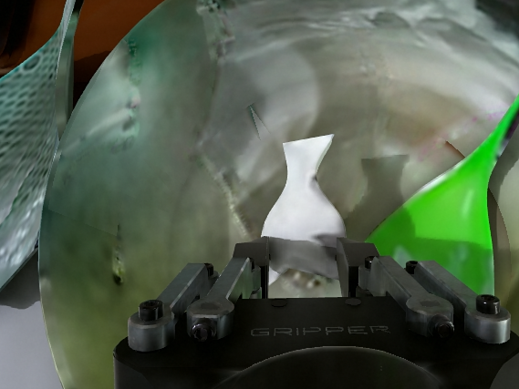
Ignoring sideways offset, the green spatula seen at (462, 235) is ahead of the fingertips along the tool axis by 4.0 cm.
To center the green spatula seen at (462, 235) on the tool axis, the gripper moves 9.0 cm right and 1.1 cm down.
